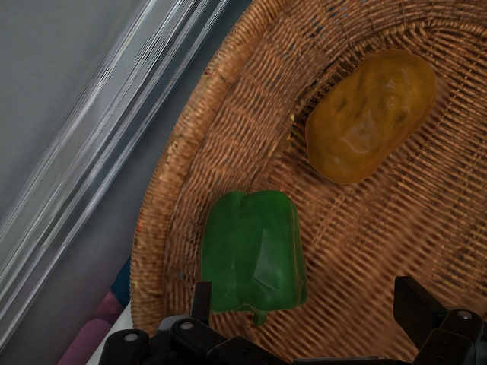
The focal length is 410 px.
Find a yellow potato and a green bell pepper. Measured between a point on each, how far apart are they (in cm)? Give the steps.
Yellow potato: pixel (395, 102), depth ≈ 23.3 cm
Green bell pepper: pixel (259, 223), depth ≈ 24.3 cm
Difference in the image plane ≈ 10.4 cm
Depth difference = 24.3 - 23.3 = 1.0 cm
Straight-line distance = √(difference in the image plane² + depth difference²) = √(10.4² + 1.0²) = 10.4 cm
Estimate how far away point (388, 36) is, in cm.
29.5
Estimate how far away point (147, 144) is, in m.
0.639
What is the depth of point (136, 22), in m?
0.448
